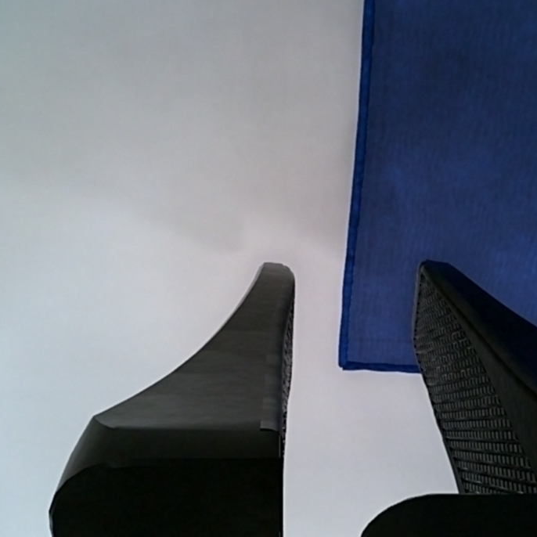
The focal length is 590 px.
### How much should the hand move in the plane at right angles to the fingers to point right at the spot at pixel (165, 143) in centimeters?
left 4.4, up 2.7

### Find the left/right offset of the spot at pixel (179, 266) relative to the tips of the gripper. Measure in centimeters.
left 4.3

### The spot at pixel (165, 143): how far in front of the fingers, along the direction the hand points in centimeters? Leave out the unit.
2.6

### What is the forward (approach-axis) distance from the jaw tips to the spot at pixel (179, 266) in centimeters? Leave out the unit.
2.6

